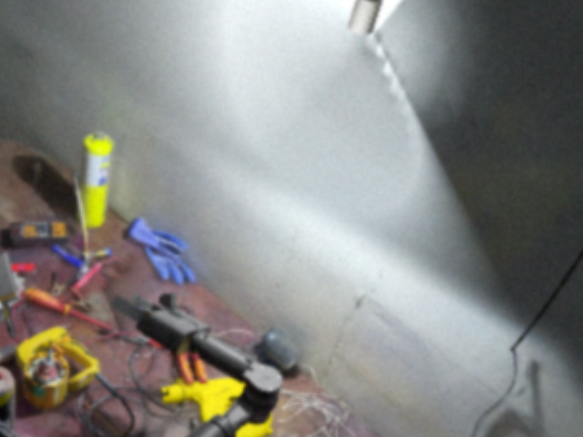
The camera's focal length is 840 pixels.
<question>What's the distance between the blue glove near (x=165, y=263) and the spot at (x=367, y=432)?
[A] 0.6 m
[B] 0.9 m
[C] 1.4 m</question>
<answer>[A]</answer>
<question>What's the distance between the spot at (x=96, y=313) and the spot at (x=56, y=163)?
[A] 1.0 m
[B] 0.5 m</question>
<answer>[B]</answer>
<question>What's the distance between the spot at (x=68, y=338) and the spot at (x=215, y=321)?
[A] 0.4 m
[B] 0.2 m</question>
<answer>[A]</answer>
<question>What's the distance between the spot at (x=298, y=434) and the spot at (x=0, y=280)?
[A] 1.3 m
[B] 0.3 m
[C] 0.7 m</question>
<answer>[C]</answer>
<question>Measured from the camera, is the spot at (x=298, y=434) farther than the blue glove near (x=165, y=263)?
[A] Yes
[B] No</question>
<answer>[B]</answer>
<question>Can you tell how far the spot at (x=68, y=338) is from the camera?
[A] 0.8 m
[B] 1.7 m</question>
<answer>[B]</answer>
